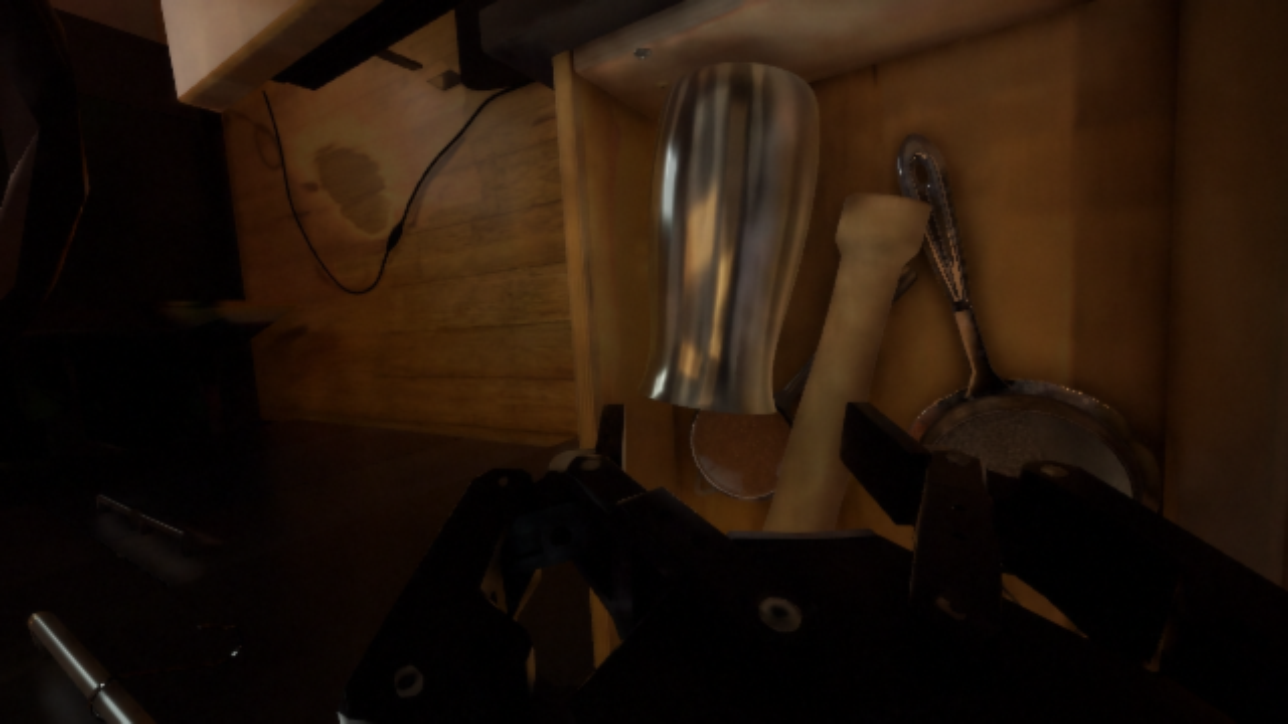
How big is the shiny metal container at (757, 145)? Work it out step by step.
Real size ≈ 15.5 cm
Edges: (704, 410), (747, 62)
Apparent size = √((747 - 704)² + (410 - 62)²) = 351 px
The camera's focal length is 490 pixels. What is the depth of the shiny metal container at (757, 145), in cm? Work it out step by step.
Depth = focal length × real size / apparent size = 490 × 15.5 / 351 = 21.6 cm
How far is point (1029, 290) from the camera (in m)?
0.232
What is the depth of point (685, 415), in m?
0.333
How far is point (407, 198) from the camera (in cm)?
138.8
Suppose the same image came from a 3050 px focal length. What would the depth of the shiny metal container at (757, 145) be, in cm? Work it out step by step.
Depth = focal length × real size / apparent size = 3050 × 15.5 / 351 = 134.7 cm
